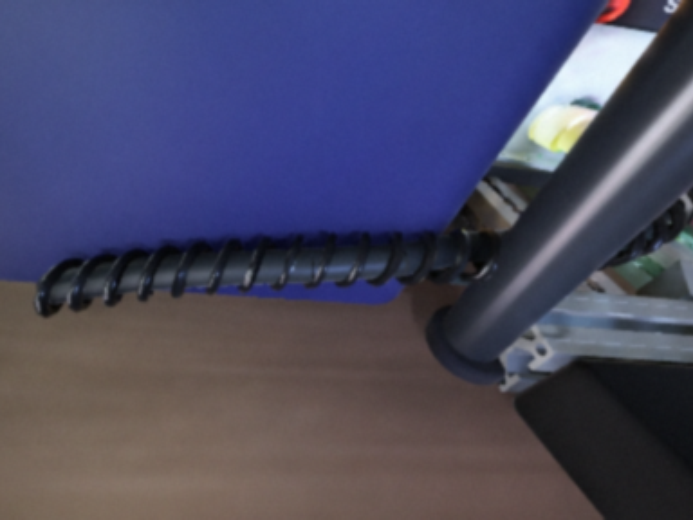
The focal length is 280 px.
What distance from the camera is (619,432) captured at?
0.350 ft

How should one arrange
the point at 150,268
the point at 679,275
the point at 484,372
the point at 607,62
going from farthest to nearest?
the point at 607,62 > the point at 679,275 > the point at 484,372 > the point at 150,268

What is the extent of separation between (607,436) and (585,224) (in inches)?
2.98

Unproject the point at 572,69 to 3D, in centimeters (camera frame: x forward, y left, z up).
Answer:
(24.8, -17.3, 15.2)

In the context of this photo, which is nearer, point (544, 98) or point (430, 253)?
point (430, 253)

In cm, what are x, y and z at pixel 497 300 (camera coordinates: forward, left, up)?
(12.3, -5.8, -1.7)

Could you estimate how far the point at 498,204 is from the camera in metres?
0.220

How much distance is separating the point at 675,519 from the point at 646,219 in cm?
9.2

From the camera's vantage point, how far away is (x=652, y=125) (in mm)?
80

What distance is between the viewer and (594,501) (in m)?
0.118

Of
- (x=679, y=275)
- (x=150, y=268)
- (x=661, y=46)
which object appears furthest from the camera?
(x=679, y=275)

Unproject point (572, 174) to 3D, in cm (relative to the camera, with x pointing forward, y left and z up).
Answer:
(9.6, -6.7, 2.7)

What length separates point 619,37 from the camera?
24.4cm

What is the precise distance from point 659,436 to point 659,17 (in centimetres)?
29.5

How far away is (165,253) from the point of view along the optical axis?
0.343ft

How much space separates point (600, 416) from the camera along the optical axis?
111 mm

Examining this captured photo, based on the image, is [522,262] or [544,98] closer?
[522,262]

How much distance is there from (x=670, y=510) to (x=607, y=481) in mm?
15

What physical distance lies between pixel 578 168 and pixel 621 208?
0.052 ft

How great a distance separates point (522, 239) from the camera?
0.111 m

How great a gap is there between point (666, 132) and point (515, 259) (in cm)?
4.9

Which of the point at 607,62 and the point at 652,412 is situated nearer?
the point at 652,412

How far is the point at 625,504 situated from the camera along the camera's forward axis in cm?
11.0
